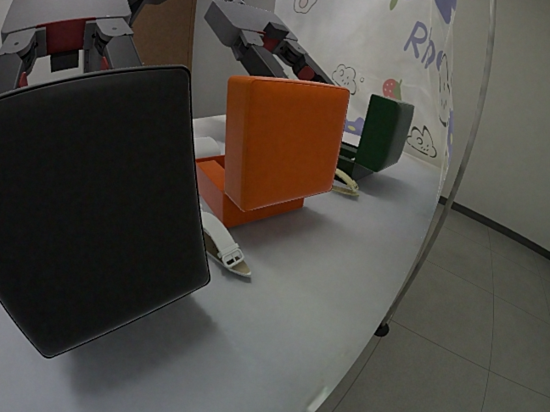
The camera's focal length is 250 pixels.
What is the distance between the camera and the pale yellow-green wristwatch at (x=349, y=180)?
0.32 m
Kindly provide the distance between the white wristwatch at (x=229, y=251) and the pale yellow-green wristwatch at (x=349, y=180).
0.20 m
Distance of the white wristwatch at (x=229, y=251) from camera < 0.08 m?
no
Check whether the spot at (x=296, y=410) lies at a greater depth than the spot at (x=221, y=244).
no
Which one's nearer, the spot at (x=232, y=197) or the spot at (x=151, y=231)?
the spot at (x=151, y=231)
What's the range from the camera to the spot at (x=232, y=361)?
0.13 m
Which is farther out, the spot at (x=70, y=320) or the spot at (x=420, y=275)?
the spot at (x=420, y=275)
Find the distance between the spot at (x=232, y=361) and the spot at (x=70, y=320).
0.09 m
